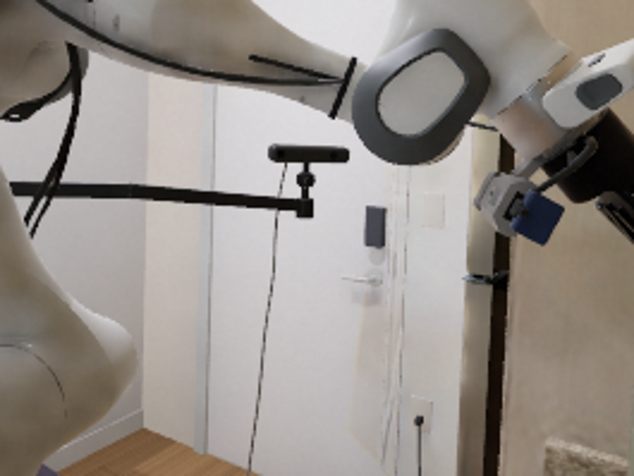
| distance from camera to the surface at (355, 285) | 205 centimetres. |
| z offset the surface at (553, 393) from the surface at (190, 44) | 34 centimetres. |
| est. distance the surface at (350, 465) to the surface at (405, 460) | 25 centimetres. |
